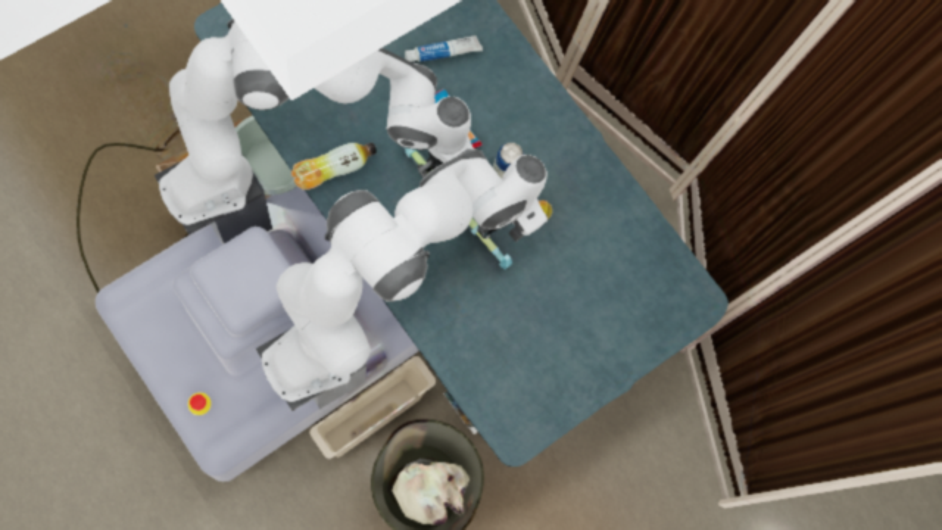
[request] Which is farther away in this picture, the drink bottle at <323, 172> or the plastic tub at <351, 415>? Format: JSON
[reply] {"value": "plastic tub"}
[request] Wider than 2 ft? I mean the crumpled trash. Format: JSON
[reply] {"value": false}
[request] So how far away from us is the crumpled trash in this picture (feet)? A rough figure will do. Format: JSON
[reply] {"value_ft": 10}
